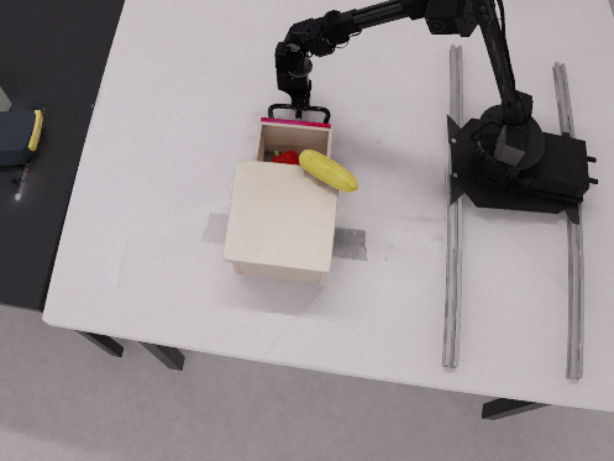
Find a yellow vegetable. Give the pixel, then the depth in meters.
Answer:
(335, 174), 0.832 meters

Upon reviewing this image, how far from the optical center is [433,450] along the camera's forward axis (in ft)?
4.940

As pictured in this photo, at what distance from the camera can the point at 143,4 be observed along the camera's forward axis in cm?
112.3

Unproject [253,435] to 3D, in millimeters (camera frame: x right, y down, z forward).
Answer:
(-128, 531, 1503)

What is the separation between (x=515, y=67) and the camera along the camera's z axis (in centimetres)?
108.6

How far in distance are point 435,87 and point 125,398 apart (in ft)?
3.644

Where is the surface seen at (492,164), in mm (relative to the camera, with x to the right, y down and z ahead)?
(292, -104, 919)

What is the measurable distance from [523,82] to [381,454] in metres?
0.972

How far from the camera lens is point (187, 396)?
153.5cm

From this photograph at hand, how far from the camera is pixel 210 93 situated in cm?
104.0

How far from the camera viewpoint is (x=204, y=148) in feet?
3.269

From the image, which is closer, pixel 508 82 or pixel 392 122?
pixel 508 82

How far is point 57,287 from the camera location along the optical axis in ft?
2.943

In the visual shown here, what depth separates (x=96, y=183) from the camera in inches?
38.11

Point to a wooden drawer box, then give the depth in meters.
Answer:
(267, 199), 0.849 meters

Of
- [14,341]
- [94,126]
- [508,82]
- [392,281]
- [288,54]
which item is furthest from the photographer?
[14,341]

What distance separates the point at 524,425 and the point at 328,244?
41.11 inches

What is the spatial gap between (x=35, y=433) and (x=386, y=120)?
1233 mm

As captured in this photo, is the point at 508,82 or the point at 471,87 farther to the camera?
the point at 471,87
